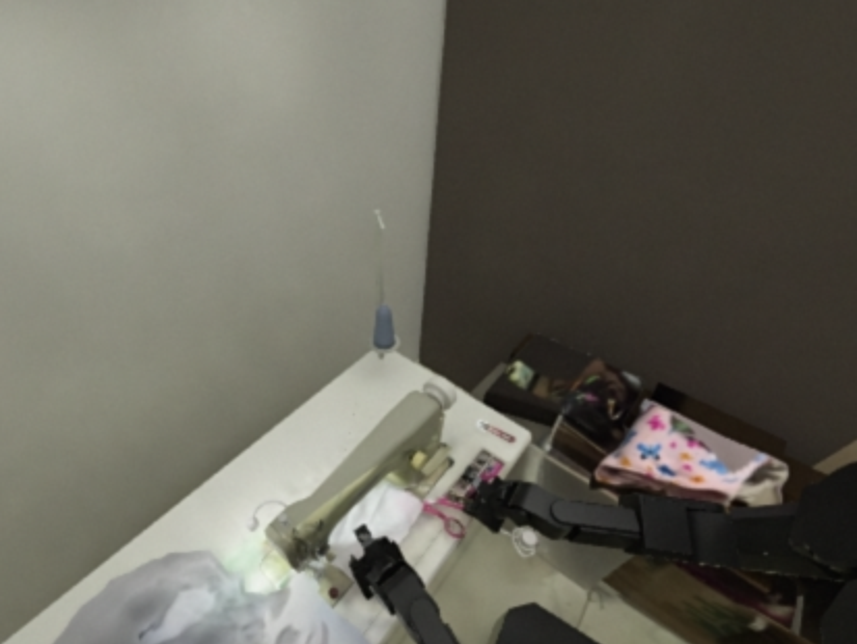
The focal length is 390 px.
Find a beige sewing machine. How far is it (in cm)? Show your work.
Pixel: (391, 464)
Opposite edges: (273, 583), (427, 397)
Apparent span = sqrt((427 - 273)^2 + (583 - 397)^2) = 241 px
Real span ≈ 50.7 cm
Depth = focal length * real span / apparent span = 390 * 50.7 / 241 = 82.0 cm
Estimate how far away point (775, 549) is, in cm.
48.6
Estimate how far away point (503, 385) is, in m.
1.273
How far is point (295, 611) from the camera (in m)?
0.762
